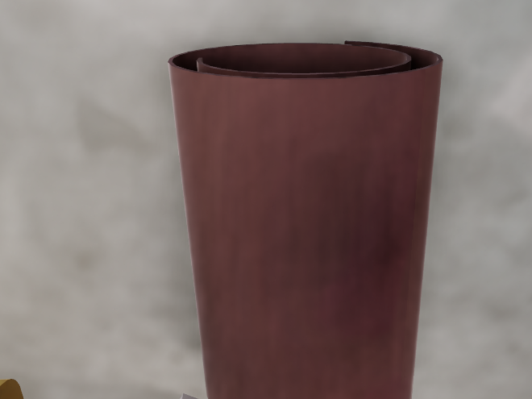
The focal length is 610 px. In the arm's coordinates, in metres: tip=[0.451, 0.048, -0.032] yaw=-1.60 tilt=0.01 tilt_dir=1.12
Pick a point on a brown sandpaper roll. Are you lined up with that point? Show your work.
Brown sandpaper roll: pixel (317, 234)
Going straight down, the gripper lands at: (275, 282)
Offset right in the image ~ 0.009 m
Offset up in the image ~ 0.011 m
Image right, in the arm's axes = (cos(yaw), sin(yaw)) = (cos(-1.60), sin(-1.60)) = (-0.029, -1.000)
Image up, in the arm's axes = (-sin(yaw), cos(yaw)) = (1.000, -0.029)
Move = offset right * image right + offset up * image up = 0.009 * (-0.029, -1.000) + 0.011 * (1.000, -0.029) = (0.011, -0.009) m
New position = tip + move = (0.451, 0.048) + (0.011, -0.009) = (0.462, 0.039) m
Distance to move = sqrt(0.011**2 + (-0.009)**2) = 0.014 m
Lined up (within 0.02 m)? 0.014 < 0.02, so yes
